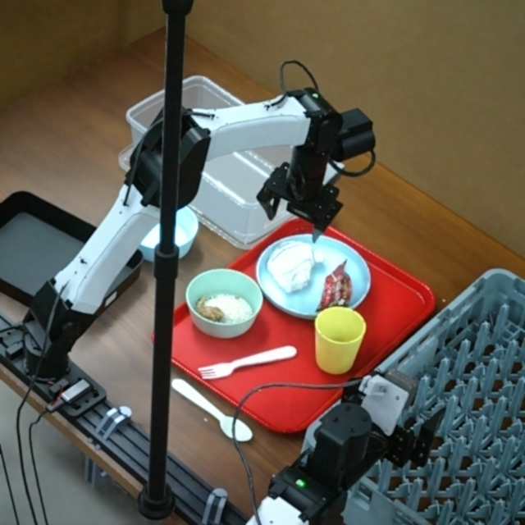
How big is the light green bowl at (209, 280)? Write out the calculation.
Physical size: about 12.0 cm
Edges: (188, 285), (255, 319)
Size in the image = sqrt((255 - 188)^2 + (319 - 285)^2) = 75 px
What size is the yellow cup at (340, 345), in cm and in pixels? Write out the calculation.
Physical size: about 10.3 cm
Edges: (340, 306), (340, 373)
Size in the image = 373 - 306 = 67 px
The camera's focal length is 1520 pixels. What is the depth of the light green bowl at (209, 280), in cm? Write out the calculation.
Depth = focal length * physical size / size in the image = 1520 * 12.0 / 75 = 243.2 cm
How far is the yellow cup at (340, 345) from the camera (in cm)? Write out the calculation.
Depth = focal length * physical size / size in the image = 1520 * 10.3 / 67 = 233.7 cm
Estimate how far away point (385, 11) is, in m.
2.523
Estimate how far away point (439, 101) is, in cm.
253.5
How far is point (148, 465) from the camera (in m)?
2.173
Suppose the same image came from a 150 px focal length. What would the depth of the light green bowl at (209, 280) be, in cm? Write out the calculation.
Depth = focal length * physical size / size in the image = 150 * 12.0 / 75 = 24.0 cm
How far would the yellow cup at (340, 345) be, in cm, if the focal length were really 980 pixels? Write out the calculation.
Depth = focal length * physical size / size in the image = 980 * 10.3 / 67 = 150.7 cm
